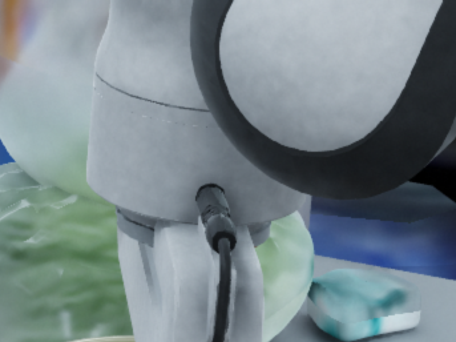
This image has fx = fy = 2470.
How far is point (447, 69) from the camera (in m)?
0.796
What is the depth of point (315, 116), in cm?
80.4
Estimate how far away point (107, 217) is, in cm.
190.4
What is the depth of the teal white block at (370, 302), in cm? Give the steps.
Physical size ~ 9.6 cm
Opposite edges: (307, 308), (421, 299)
Size in the image = sqrt((421 - 307)**2 + (308 - 299)**2) = 114 px
Distance = focal length * physical size / size in the image = 2470 * 9.6 / 114 = 208.0 cm
